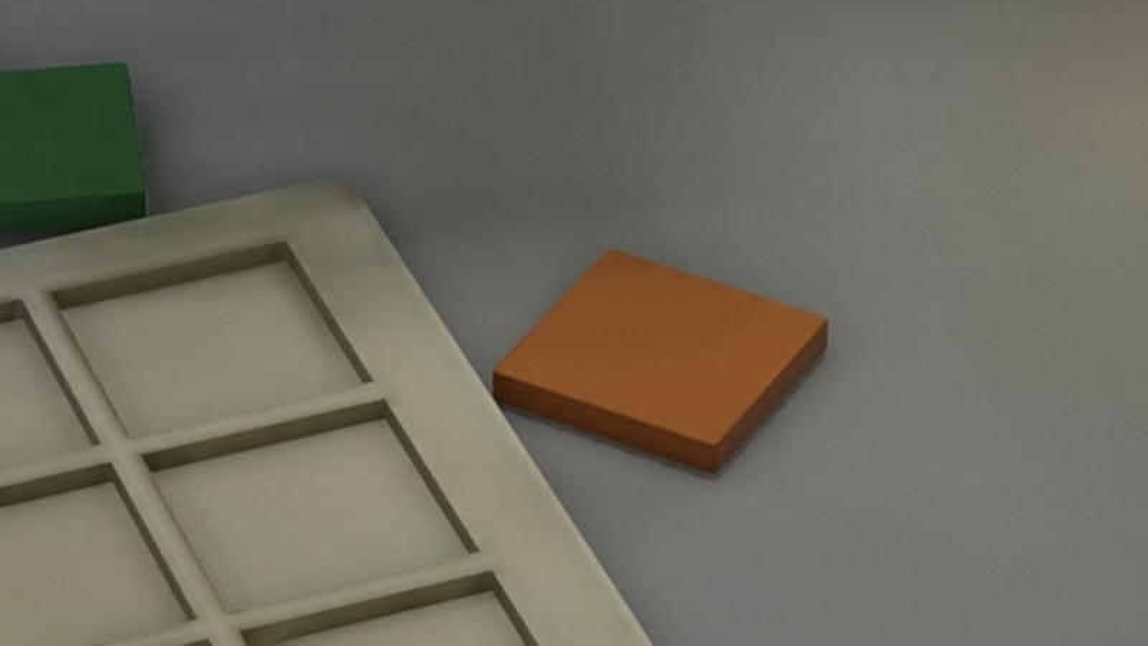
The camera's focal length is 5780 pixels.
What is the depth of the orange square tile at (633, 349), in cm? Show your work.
Physical size ≈ 2.6 cm
Edges: (541, 319), (781, 399)
Size in pixels = √((781 − 541)² + (399 − 319)²) = 253 px
Depth = focal length × physical size / size in pixels = 5780 × 2.6 / 253 = 59.4 cm
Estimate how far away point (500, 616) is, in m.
0.543
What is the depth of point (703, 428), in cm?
56.5
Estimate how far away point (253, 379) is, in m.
0.575
